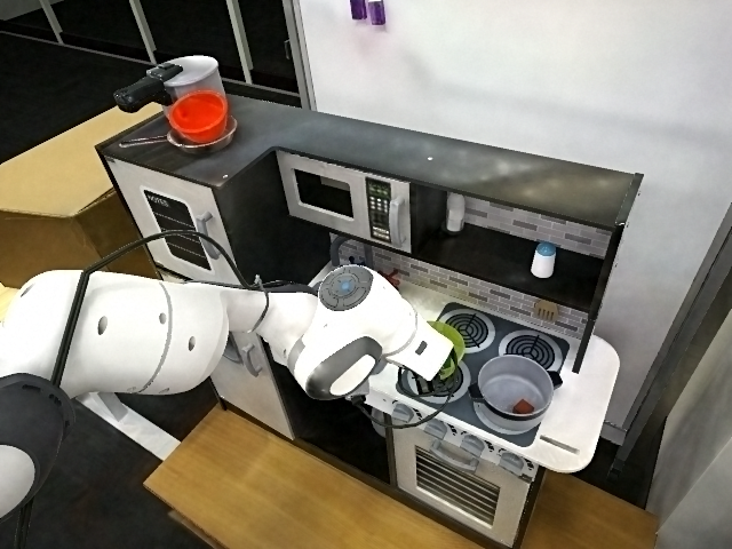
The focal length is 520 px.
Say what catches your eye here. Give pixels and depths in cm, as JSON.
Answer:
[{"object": "microwave", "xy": [347, 199], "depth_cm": 93.8}, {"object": "grey pot", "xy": [514, 371], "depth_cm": 94.8}]

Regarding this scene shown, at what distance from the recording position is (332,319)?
630mm

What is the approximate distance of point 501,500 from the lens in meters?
1.029

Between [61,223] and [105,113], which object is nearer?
[61,223]

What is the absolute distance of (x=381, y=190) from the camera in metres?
0.865

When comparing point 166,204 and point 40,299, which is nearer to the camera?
point 40,299

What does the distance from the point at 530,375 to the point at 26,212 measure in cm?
117.1

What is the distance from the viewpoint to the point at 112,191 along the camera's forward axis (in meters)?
1.259

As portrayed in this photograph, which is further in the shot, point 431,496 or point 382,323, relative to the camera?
point 431,496

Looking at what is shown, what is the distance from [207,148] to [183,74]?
171 millimetres

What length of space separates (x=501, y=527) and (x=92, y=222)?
1.153m

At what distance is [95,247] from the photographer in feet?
4.107

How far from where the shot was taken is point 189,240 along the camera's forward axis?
101.2 centimetres

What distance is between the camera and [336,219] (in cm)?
97.2

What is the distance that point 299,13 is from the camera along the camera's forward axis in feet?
4.052

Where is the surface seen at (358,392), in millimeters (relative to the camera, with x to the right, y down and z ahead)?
(-11, 173, 757)

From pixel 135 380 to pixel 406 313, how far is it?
0.360 meters

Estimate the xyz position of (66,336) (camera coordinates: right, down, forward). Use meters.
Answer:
(-0.231, 0.048, 0.401)
